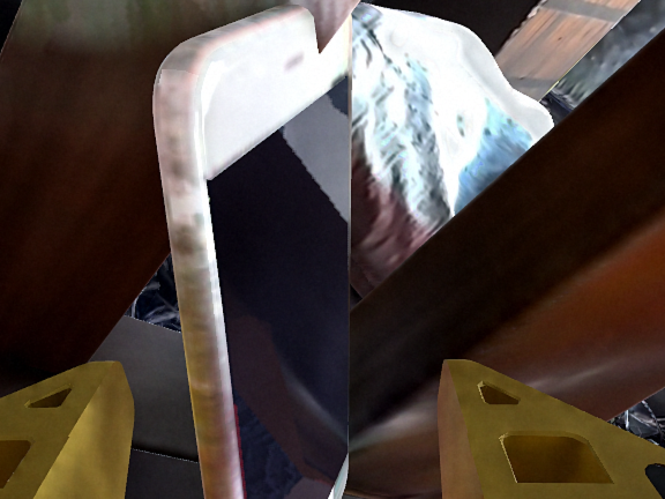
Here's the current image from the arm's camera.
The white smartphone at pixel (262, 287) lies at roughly 10 centimeters from the camera.
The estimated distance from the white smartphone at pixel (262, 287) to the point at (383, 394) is 8 centimeters.
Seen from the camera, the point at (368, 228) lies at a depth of 64 centimeters.
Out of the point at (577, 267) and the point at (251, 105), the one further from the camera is the point at (577, 267).
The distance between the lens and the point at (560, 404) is 9 centimeters.
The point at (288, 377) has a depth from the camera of 12 centimeters.
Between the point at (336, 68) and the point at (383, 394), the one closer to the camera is the point at (336, 68).
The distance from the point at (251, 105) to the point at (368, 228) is 55 centimeters.
